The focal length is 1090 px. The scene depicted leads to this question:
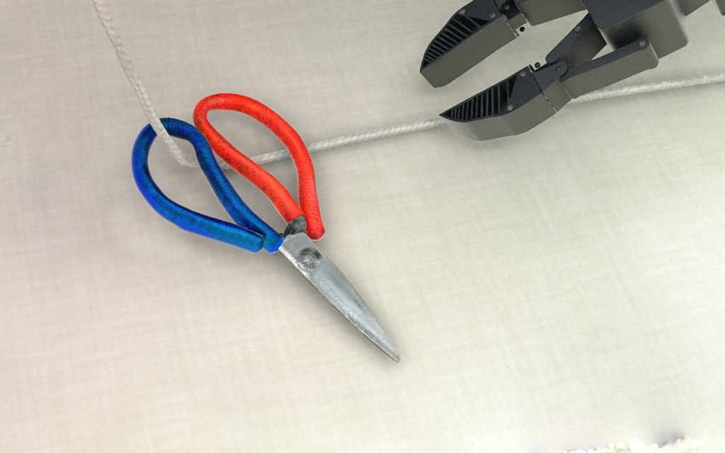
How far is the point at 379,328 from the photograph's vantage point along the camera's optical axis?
23.61 inches

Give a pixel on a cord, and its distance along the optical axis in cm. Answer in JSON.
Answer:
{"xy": [139, 92], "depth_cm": 58.0}

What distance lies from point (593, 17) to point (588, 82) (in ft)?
0.128

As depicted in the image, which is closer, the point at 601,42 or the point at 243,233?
the point at 243,233

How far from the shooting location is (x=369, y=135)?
68.5 centimetres

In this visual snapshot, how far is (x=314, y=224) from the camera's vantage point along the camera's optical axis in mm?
626

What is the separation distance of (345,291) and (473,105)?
141 mm

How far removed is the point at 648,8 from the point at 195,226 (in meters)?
0.280

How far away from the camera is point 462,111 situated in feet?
2.152

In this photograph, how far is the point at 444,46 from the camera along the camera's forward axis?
26.79 inches

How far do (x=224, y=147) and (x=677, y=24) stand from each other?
27.2 centimetres

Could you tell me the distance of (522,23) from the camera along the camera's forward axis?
680 mm

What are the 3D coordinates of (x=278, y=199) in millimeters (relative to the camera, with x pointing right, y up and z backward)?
(-49, 16, -631)

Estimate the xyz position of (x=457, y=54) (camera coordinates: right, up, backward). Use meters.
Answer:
(0.060, 0.108, -0.682)

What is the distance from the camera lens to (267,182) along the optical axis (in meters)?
0.633

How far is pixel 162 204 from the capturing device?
0.601 metres

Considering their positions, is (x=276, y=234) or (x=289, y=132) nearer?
(x=276, y=234)

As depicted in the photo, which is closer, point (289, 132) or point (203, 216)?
point (203, 216)
